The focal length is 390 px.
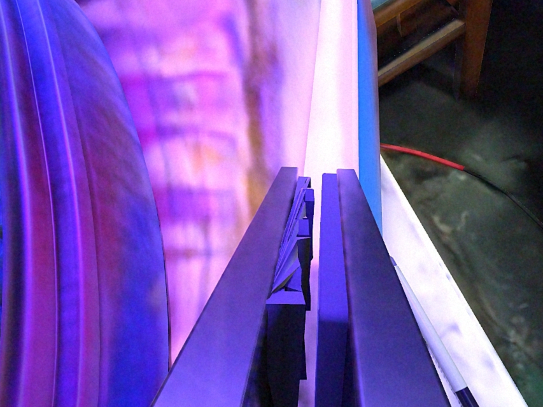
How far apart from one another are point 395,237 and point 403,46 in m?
0.97

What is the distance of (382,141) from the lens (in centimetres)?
98.2

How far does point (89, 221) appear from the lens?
6.8 centimetres

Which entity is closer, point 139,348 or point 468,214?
point 139,348

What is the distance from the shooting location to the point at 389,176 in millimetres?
257

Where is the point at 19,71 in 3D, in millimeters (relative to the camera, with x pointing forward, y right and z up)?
(76, -47, 25)

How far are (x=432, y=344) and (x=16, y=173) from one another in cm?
20.8

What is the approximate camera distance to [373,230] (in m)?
0.06

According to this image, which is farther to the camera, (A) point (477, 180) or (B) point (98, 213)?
(A) point (477, 180)

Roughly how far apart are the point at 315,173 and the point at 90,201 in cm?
6.3

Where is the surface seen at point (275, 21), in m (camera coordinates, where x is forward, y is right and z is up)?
(0.101, 0.001, 0.047)

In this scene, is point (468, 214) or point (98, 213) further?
point (468, 214)

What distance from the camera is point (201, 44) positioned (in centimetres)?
9.3

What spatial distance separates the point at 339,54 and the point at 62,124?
0.09 m

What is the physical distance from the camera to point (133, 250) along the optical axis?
0.08m

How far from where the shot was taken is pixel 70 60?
8.4 cm

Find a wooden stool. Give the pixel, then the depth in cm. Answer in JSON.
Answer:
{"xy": [471, 19], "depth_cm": 68.7}

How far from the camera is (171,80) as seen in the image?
9.4 centimetres
